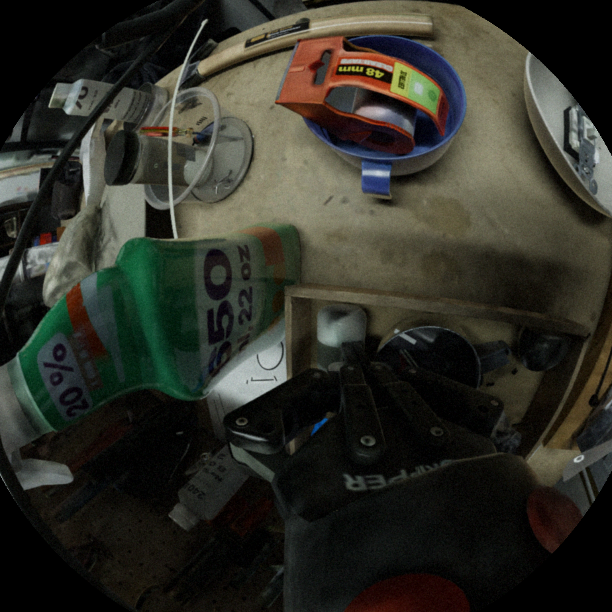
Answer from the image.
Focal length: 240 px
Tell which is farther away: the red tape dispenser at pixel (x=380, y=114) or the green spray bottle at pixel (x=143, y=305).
the red tape dispenser
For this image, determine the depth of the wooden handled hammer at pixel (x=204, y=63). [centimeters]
around 15.4 cm
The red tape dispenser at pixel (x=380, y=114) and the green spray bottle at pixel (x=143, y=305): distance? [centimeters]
around 15.9 cm
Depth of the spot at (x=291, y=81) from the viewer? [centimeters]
around 9.6 cm
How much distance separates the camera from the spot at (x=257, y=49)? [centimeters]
around 13.6 cm
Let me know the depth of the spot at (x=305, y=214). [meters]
around 0.190 m
